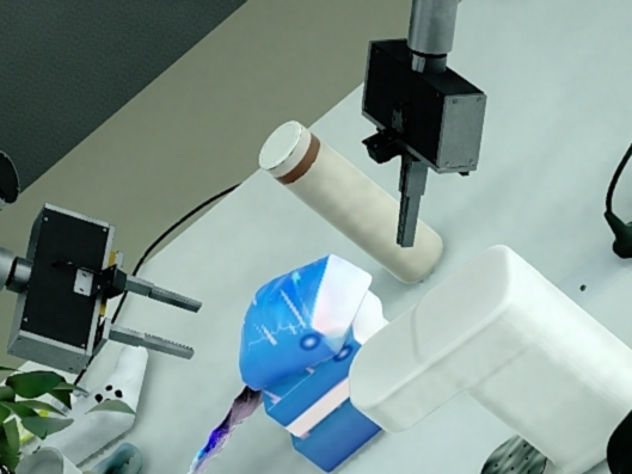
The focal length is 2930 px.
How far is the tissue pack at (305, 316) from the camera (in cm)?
295.1
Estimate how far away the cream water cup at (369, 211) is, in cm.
307.6
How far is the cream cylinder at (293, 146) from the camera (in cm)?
302.9
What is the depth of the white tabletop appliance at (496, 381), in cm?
270.1
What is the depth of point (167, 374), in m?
3.397
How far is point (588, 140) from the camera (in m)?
3.023
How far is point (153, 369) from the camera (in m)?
3.429
